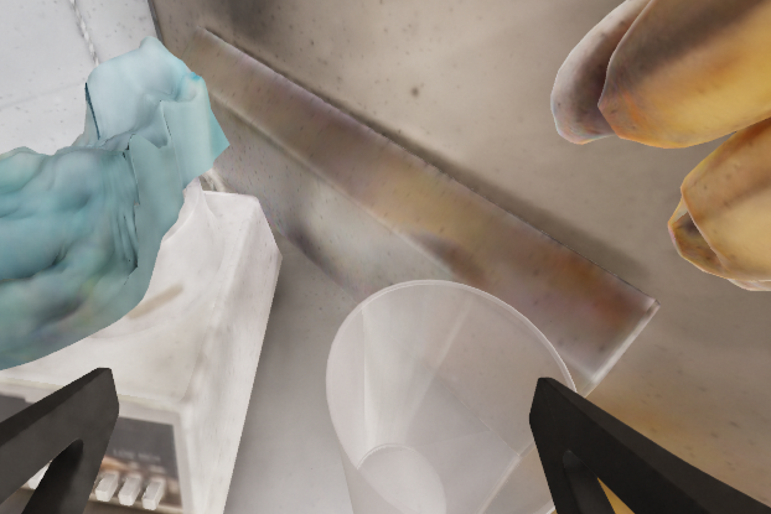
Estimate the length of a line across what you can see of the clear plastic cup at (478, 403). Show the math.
True size ≈ 9.0 cm
Edges: (335, 435), (573, 382)
Size in pixels = √((573 − 335)² + (435 − 382)²) = 244 px
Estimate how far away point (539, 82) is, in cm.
20.9
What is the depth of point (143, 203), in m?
0.189
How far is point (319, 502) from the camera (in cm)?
27.1
